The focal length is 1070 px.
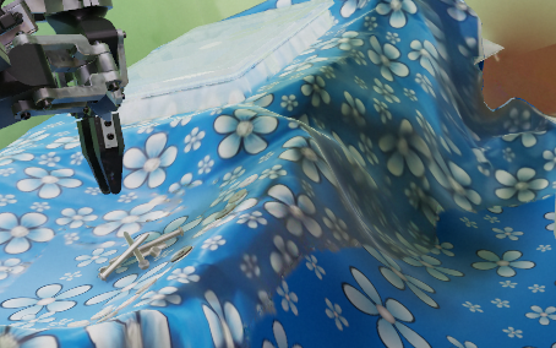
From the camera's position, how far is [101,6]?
0.786 meters

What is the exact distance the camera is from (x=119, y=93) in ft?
2.552

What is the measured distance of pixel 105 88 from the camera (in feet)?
1.783

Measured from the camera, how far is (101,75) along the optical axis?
0.546 meters

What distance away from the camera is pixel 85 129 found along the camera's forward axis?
0.812 m

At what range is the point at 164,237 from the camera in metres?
0.830

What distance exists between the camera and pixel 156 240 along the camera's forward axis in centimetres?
82.8

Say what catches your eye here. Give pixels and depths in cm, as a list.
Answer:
- clear plastic compartment box (225,79): 102.9 cm
